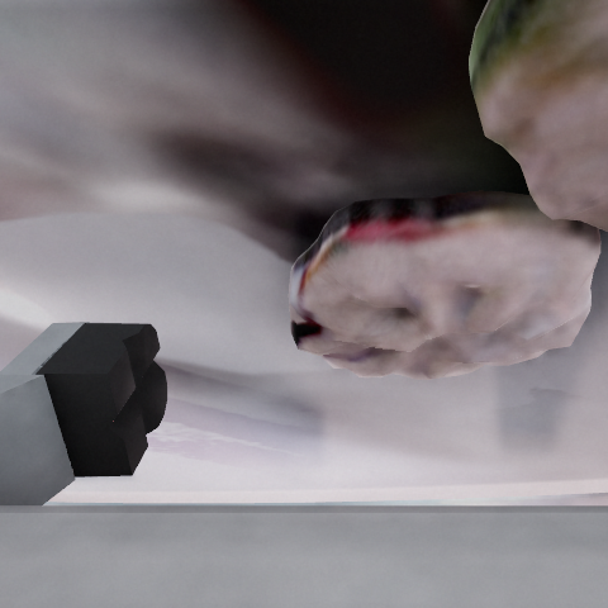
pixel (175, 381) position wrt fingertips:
left 3 inches / down 3 inches / forward 3 inches
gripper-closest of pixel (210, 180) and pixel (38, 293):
pixel (210, 180)
